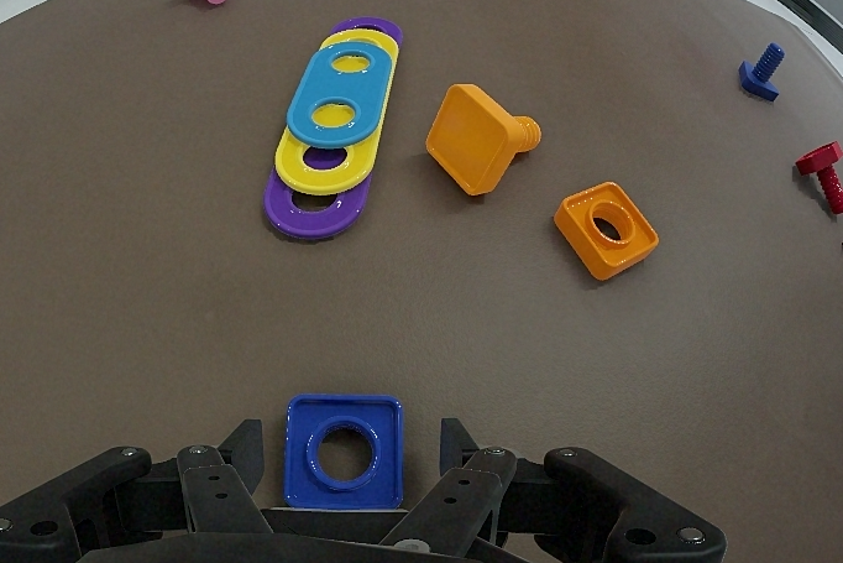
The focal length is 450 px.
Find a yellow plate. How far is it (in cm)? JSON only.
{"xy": [291, 166], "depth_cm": 21.6}
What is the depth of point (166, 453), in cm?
17.2
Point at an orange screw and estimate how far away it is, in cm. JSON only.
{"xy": [485, 142], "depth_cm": 19.4}
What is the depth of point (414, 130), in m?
0.238
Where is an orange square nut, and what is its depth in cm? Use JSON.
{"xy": [600, 199], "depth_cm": 20.8}
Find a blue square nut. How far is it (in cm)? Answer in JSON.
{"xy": [383, 495], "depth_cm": 15.7}
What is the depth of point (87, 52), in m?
0.292
